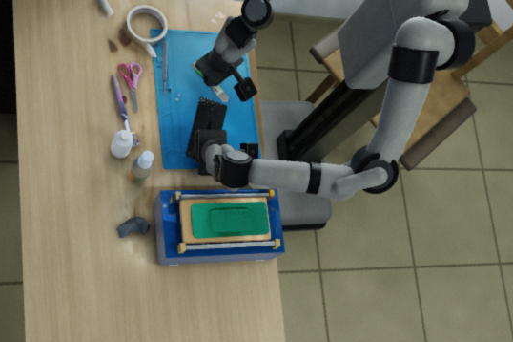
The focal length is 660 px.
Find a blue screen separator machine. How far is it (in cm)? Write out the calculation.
Pixel: (180, 225)
Edge pixels: (155, 228), (281, 221)
Apparent size = sqrt((281 - 155)^2 + (228 - 221)^2) = 126 px
Real size ≈ 28.5 cm
Depth = focal length * real size / apparent size = 660 * 28.5 / 126 = 149.3 cm
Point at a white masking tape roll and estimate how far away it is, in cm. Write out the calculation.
Pixel: (136, 37)
Edge pixels: (126, 20), (164, 37)
Apparent size = sqrt((164 - 126)^2 + (37 - 20)^2) = 42 px
Real size ≈ 10.0 cm
Depth = focal length * real size / apparent size = 660 * 10.0 / 42 = 157.1 cm
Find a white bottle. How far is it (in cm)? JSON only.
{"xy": [116, 148], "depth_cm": 146.7}
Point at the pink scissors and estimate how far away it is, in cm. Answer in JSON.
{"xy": [130, 88], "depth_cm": 155.6}
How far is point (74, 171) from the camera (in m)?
1.476
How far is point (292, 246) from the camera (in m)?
2.531
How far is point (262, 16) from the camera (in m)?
1.368
